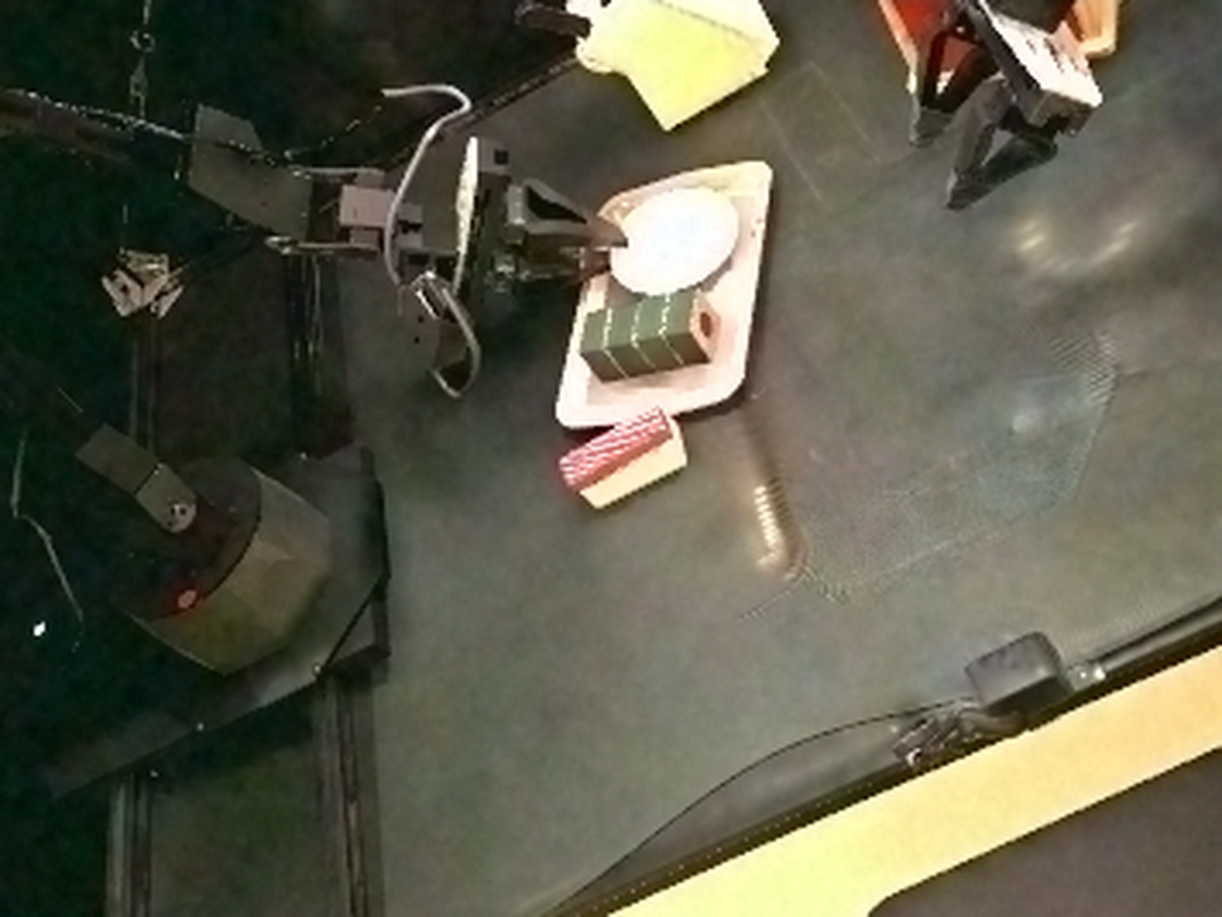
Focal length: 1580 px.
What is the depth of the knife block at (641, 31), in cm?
118.3
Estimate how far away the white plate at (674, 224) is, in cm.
119.4
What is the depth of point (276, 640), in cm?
105.1
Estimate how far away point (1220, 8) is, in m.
1.070
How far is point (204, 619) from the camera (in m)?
1.020
